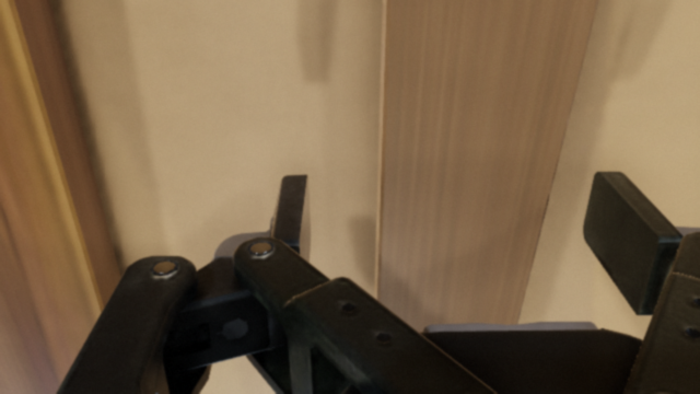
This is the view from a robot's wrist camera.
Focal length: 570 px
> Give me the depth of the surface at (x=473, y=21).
Approx. 13.0cm.
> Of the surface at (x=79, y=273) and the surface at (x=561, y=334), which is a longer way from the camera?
The surface at (x=79, y=273).
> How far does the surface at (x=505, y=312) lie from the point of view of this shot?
Approx. 18.8cm.
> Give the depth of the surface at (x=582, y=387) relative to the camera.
Approx. 8.4cm.
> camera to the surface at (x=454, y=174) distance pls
Approx. 15.5cm.
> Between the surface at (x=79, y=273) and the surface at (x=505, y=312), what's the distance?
Approx. 13.7cm.
